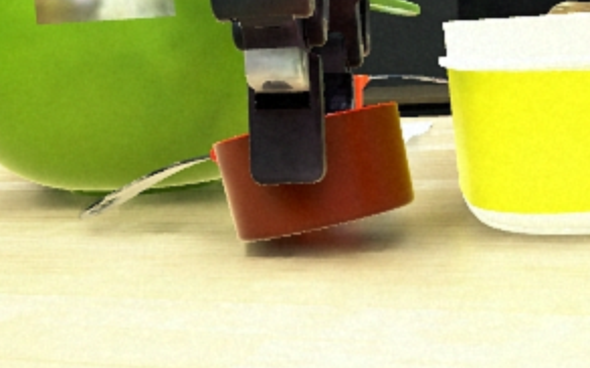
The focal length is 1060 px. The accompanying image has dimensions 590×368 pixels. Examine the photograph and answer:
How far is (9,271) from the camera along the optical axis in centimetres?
33.4

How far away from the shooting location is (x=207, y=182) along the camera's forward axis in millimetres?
489

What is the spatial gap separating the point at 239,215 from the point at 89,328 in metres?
0.083

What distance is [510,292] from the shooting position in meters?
0.271

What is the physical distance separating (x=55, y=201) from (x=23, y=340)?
22.8 cm

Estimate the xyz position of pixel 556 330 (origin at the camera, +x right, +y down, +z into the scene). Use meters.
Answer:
(0.059, 0.033, 0.236)

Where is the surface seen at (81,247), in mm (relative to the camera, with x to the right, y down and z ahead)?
(-73, 22, 366)

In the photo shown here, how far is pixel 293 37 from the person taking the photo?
0.974 ft

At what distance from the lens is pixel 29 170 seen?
458 mm

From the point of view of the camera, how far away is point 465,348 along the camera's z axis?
22.7cm

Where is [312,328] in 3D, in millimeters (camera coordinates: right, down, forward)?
(4, 34, 250)

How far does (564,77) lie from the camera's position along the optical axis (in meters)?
0.317

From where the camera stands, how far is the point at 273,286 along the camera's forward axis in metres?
0.294

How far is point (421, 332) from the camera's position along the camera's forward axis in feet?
0.790
